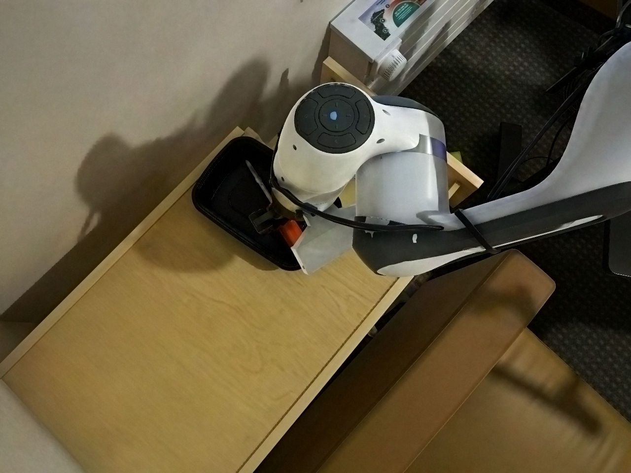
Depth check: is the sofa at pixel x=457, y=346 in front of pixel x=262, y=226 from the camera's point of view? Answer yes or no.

No

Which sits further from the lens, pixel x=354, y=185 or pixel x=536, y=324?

Pixel x=536, y=324

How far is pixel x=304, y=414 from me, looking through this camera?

~127.4 cm

